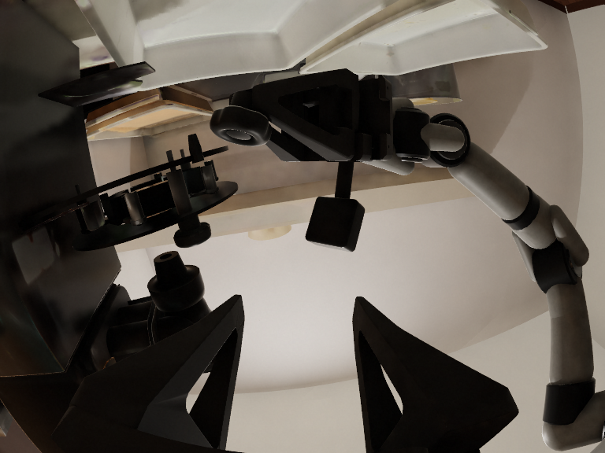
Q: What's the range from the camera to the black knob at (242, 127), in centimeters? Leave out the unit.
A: 13.3
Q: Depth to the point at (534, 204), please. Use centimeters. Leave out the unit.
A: 27.8
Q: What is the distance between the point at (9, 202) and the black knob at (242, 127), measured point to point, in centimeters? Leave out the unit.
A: 22.2
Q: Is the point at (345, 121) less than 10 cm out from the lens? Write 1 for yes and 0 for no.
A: 0
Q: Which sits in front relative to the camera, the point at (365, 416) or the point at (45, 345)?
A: point at (365, 416)
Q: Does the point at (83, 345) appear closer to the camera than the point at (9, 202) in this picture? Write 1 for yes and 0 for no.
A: 0
